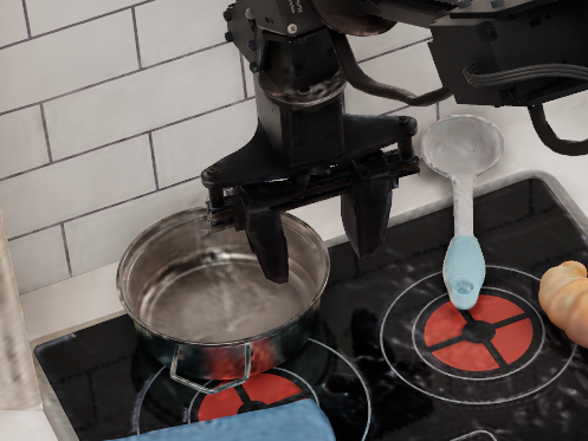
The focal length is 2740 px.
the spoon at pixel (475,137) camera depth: 1.4m
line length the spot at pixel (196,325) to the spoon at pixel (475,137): 0.2m
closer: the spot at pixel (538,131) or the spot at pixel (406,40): the spot at pixel (538,131)
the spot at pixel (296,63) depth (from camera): 1.2m
